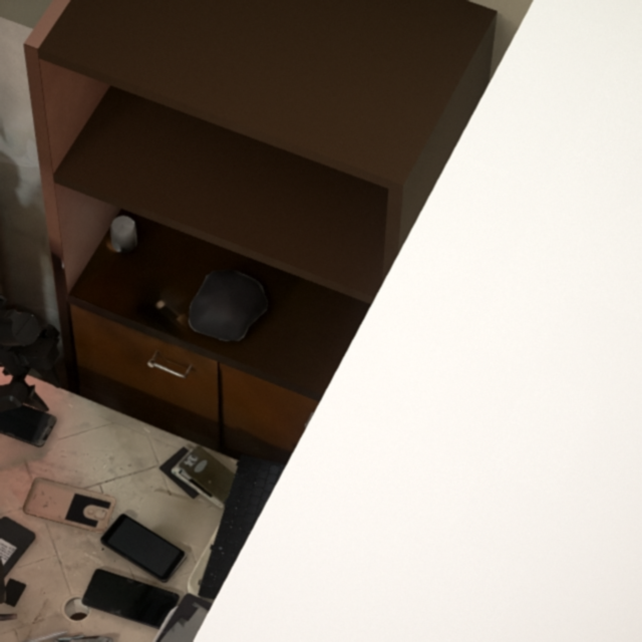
the grey cylinder at (127, 239) observed depth:
4.50 metres
straight-line distance the dark rounded slab at (221, 309) to the grey cylinder at (127, 239):
0.24 metres
depth reading for the spot at (180, 415):
4.67 metres
the dark rounded slab at (221, 309) distance from lens:
4.40 metres
the black phone at (153, 553) depth estimate:
4.40 metres
range to the spot at (349, 203):
4.15 metres
